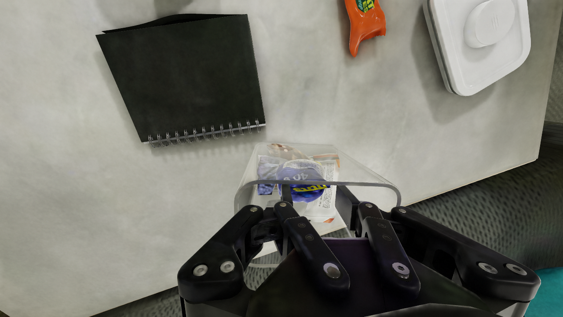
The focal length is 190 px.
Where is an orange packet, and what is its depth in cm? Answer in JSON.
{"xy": [366, 25], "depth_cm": 23.4}
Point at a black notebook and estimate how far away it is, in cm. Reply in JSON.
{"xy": [221, 92], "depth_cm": 25.2}
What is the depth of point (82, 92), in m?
0.26
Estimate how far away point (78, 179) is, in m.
0.30
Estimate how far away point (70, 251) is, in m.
0.35
